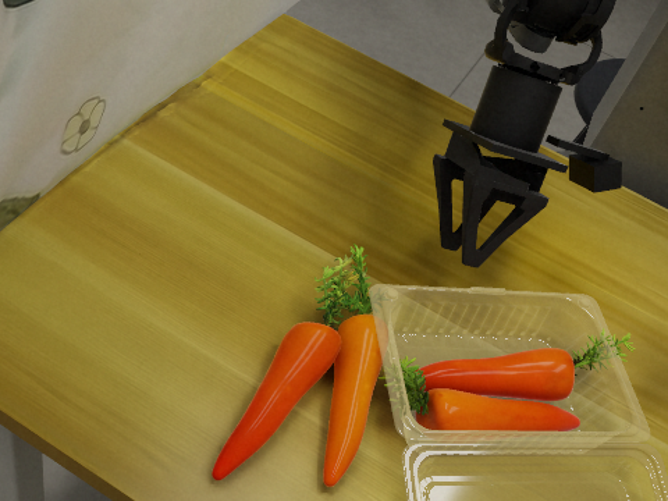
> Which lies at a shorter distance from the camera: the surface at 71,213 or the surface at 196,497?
The surface at 196,497
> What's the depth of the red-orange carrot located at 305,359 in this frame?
Around 25.2 inches
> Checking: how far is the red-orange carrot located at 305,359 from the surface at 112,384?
Around 5.8 inches
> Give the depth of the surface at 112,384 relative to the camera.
Around 24.8 inches
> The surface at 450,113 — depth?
Around 37.7 inches
